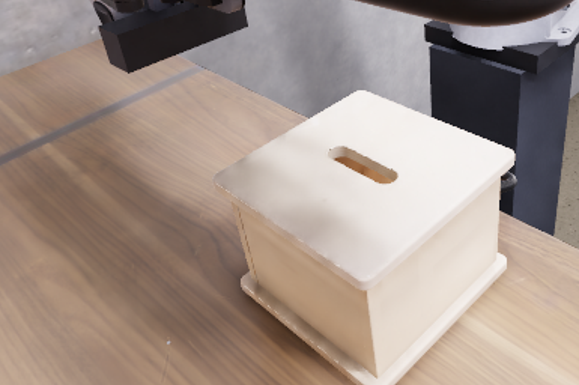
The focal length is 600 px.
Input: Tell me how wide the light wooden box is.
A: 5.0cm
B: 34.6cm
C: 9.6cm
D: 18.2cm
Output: D
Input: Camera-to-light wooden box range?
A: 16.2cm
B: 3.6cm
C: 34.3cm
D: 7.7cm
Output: C
